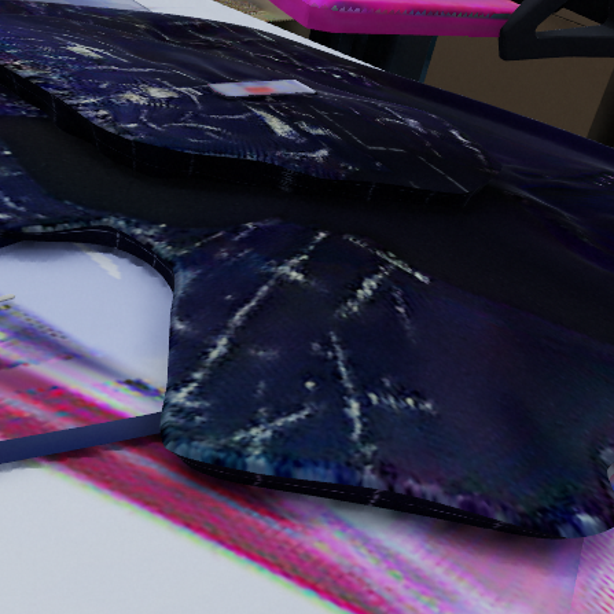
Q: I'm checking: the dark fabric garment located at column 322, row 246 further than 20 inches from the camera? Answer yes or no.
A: no
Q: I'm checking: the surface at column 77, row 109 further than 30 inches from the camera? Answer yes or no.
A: no
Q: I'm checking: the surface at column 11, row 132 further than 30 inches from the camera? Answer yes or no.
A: no
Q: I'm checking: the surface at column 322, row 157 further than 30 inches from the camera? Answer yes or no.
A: no
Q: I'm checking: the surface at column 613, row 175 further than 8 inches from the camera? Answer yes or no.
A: yes
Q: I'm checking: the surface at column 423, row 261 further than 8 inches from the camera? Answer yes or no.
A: yes
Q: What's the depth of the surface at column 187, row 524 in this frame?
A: I'd estimate 9.3 inches.
